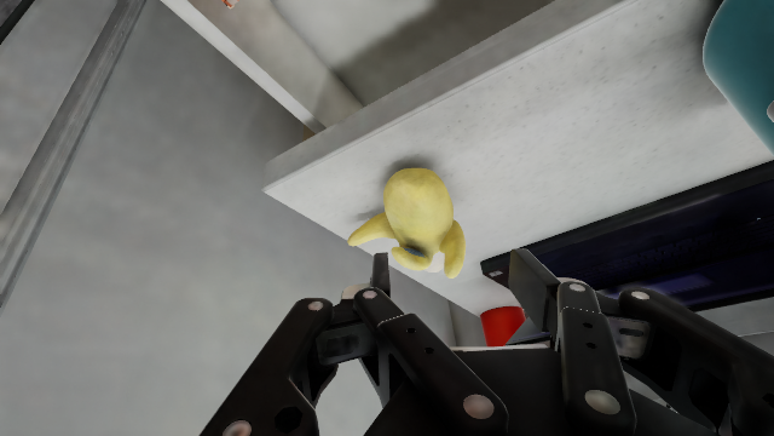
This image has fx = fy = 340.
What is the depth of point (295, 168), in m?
0.27
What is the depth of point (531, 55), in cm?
19.4
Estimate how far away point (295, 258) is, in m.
0.40
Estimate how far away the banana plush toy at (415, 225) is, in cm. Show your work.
Real span: about 7.1 cm
Endpoints: (400, 265), (436, 174)
Apparent span = sqrt((436 - 400)^2 + (265 - 174)^2) = 98 px
Distance from the camera = focal length * real span / apparent span = 340 * 7.1 / 98 = 24.6 cm
